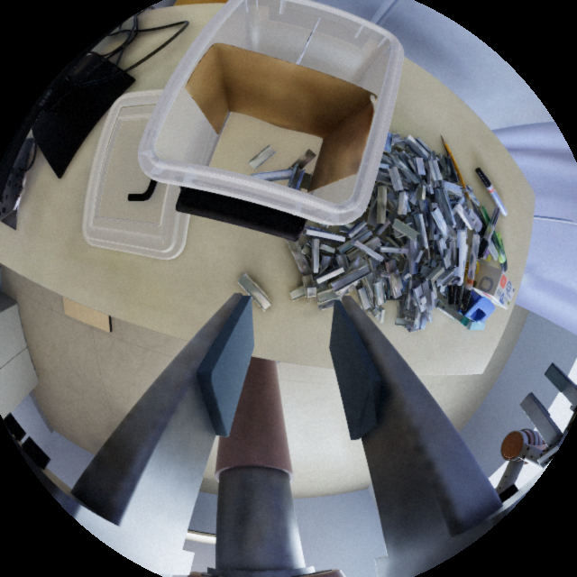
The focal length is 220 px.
Q: i need the depth for the metal strip near (x=340, y=285)
In inches, please. Roughly is fine. Write numbers in words.
A: Ten inches
Q: Okay, how far behind the clear plastic box near (x=224, y=185) does the spot at (x=83, y=249) sit (inches)? Roughly is fine. Write numbers in words.
A: Four inches
Q: depth check: the spot at (x=279, y=420) vs the brown cardboard divider near (x=333, y=111), which is farther
A: The spot at (x=279, y=420)
